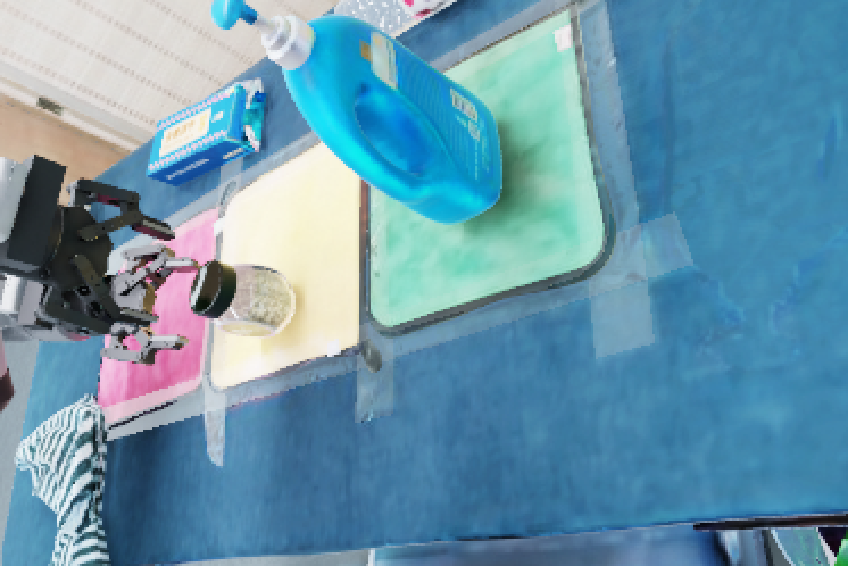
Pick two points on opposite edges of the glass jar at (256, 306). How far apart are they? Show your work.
Actual span ~ 8.9 cm
Edge pixels: (247, 336), (270, 266)
Span in pixels = sqrt((270 - 247)**2 + (336 - 266)**2) = 74 px
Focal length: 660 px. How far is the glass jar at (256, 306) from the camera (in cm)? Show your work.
Depth = focal length * actual span / span in pixels = 660 * 8.9 / 74 = 79.4 cm
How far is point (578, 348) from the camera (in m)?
0.547
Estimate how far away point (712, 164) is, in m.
0.519
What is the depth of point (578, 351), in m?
0.546
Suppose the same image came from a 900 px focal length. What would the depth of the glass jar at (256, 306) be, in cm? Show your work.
Depth = focal length * actual span / span in pixels = 900 * 8.9 / 74 = 108.2 cm
